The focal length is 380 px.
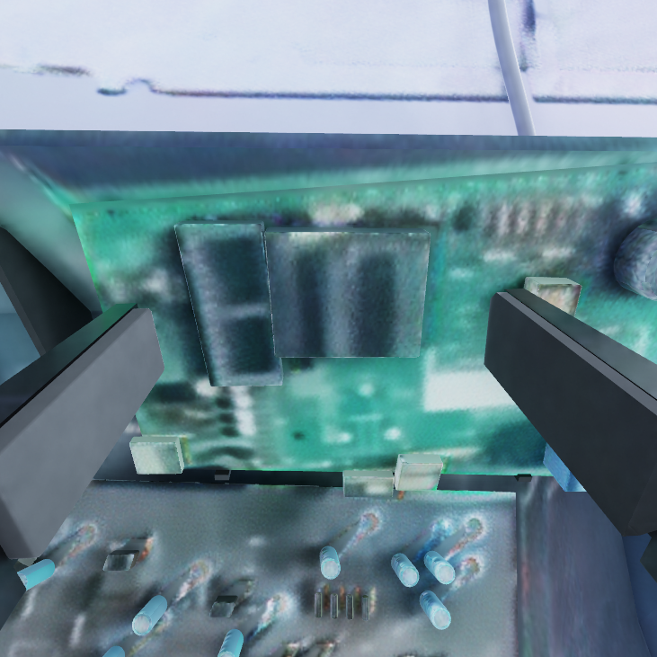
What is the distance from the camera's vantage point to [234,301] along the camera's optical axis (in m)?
0.084

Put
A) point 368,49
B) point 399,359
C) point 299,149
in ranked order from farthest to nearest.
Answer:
point 368,49 > point 399,359 > point 299,149

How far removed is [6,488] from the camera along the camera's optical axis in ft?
0.126

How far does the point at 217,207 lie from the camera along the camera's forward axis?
0.264 feet

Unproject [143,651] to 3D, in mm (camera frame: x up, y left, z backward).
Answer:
(-88, 50, -102)

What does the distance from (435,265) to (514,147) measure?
2.7cm

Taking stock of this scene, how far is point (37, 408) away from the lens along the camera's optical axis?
0.045 m

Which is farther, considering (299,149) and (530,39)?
(530,39)

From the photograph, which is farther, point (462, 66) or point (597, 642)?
point (462, 66)

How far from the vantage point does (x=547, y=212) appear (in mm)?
84

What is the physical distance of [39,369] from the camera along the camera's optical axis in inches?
2.05

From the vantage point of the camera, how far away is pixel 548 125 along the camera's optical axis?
197 mm

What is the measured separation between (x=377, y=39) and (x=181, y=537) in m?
0.235

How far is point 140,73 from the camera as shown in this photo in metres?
0.181

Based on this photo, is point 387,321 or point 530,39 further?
point 530,39

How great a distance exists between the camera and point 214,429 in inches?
4.09

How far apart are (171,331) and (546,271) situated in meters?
0.089

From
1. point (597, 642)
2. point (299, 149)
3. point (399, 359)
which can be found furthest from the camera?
point (597, 642)

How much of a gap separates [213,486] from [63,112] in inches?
7.05

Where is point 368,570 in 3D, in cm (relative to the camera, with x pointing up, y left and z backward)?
(-7.0, -1.1, -11.0)

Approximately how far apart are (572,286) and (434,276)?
30 millimetres

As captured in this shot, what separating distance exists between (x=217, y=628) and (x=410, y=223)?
118mm

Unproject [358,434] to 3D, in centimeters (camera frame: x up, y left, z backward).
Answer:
(-3.0, -0.8, -10.7)
